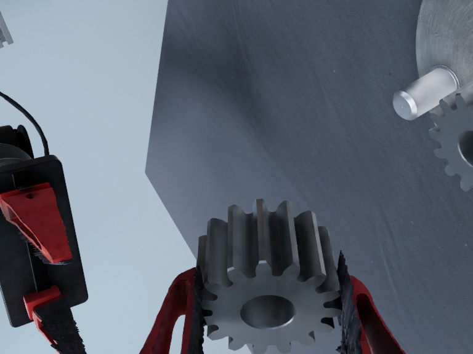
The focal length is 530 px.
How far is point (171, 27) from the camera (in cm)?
54.2
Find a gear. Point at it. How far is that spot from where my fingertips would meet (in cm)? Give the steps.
Where the fingertips would meet: pixel (267, 273), depth ≈ 16.0 cm
Gear: pixel (268, 262), depth ≈ 13.7 cm
Ahead = object depth − fingertip depth = 13.7 − 16.0 = -2.3 cm
Right of the fingertips ≈ -0.1 cm
Down from the fingertips ≈ -0.7 cm
Straight-line distance = √(ahead² + right² + down²) = √((-2.3)² + (-0.1)² + (-0.7)²) = 2.4 cm
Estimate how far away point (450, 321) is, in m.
0.350
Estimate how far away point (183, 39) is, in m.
0.528
